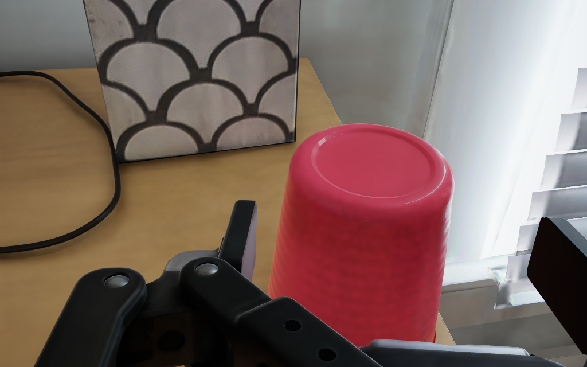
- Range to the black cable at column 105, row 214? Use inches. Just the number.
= 10
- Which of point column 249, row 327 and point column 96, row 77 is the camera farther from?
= point column 96, row 77
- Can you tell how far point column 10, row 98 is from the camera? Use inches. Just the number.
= 14
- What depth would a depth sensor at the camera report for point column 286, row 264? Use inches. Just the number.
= 7
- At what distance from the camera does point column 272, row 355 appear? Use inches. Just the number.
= 3
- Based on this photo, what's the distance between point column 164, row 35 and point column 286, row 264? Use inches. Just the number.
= 6
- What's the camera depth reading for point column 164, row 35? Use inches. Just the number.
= 11
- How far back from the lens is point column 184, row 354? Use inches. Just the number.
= 4
